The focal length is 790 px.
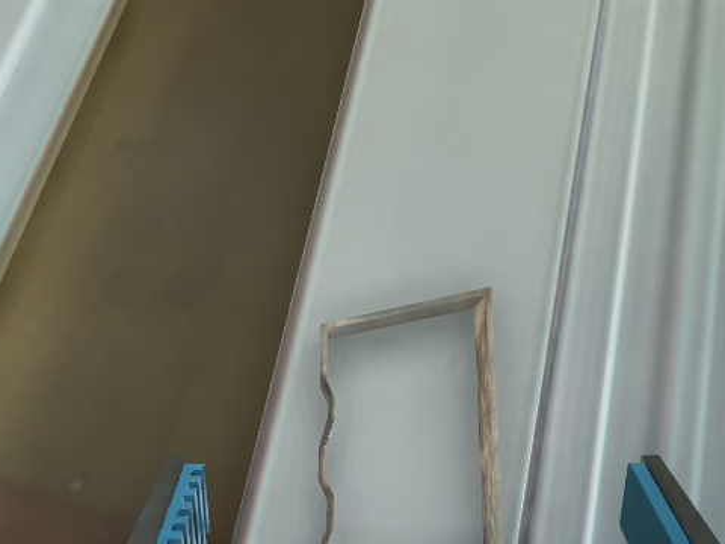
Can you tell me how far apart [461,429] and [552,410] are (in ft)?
0.080

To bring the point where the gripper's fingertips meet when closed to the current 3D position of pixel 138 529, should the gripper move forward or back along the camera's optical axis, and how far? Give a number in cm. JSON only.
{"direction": "back", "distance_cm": 2.3}

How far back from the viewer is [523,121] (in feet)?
0.748

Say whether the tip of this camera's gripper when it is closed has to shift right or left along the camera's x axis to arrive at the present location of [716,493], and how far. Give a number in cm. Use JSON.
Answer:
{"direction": "right", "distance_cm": 8.0}

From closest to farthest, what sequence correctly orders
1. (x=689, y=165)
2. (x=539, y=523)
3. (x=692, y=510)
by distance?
1. (x=692, y=510)
2. (x=539, y=523)
3. (x=689, y=165)

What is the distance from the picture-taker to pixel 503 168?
0.224 m

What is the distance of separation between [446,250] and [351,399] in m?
0.048

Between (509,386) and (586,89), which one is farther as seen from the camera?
(586,89)

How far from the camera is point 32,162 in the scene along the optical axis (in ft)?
0.851

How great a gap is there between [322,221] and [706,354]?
0.108m

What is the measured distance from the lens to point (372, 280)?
0.701 feet

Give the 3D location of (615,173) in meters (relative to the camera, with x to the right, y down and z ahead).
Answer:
(0.072, -0.028, 0.225)

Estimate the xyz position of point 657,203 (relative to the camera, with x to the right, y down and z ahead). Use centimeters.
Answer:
(8.3, -1.9, 22.4)

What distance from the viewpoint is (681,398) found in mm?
206

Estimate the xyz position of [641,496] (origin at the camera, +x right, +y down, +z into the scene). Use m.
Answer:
(0.053, 0.043, 0.151)

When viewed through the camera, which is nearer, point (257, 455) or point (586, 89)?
point (257, 455)

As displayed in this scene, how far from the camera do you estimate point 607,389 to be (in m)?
0.208

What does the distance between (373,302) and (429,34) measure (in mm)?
84

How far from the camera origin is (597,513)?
200mm

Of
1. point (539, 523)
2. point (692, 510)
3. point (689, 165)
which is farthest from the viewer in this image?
point (689, 165)

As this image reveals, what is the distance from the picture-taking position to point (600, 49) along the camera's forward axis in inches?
9.31

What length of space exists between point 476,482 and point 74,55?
0.189 metres

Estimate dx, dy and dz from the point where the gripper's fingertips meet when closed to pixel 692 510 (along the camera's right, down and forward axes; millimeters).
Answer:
(49, -2, -18)

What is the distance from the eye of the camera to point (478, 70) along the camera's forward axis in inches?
9.13

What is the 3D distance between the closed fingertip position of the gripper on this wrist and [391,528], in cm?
4.0

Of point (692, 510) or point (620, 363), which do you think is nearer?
point (692, 510)

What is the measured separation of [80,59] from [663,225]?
19.6 cm
